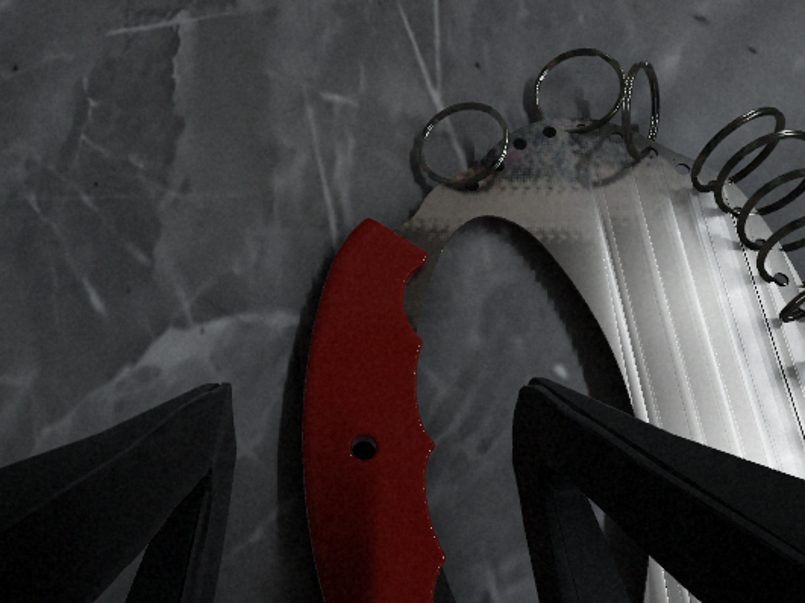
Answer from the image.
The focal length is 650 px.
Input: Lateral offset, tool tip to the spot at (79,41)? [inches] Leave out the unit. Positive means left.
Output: 3.3
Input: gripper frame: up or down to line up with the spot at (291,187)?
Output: up
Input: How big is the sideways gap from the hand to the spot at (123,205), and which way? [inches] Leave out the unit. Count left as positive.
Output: 2.6
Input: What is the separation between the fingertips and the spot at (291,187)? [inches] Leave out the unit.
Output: 3.6
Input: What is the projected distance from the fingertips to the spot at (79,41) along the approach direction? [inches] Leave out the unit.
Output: 4.8
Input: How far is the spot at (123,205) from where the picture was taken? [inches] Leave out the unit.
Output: 6.8
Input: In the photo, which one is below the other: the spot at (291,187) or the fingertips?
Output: the fingertips
